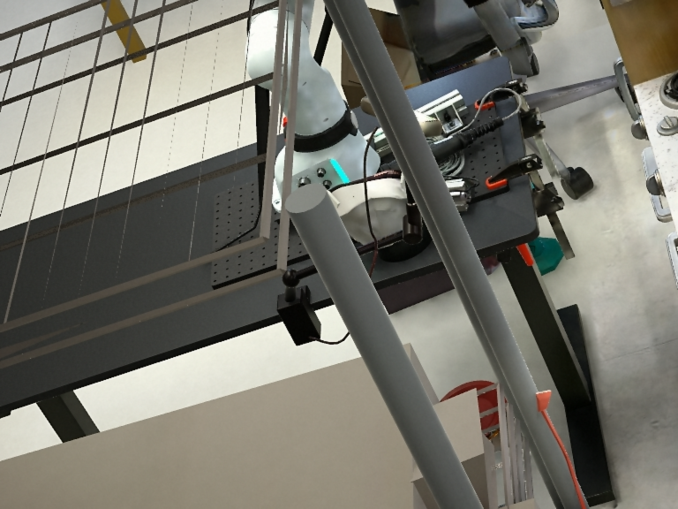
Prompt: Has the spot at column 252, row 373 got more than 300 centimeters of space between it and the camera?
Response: Yes

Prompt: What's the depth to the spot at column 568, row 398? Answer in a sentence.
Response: Seen from the camera, the spot at column 568, row 398 lies at a depth of 394 centimeters.

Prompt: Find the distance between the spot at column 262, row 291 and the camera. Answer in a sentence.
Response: In this image, the depth of the spot at column 262, row 291 is roughly 353 centimeters.

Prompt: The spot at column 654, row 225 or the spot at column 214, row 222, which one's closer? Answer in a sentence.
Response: In this photo, of the spot at column 214, row 222 and the spot at column 654, row 225, the one closer to the camera is the spot at column 214, row 222.

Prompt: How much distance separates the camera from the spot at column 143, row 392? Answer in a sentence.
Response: The spot at column 143, row 392 has a depth from the camera of 464 centimeters.

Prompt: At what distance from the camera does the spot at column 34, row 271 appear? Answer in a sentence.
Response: The image puts the spot at column 34, row 271 at a depth of 389 centimeters.

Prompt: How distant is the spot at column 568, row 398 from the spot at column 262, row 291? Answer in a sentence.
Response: Between the spot at column 262, row 291 and the spot at column 568, row 398, the distance is 78 centimeters.

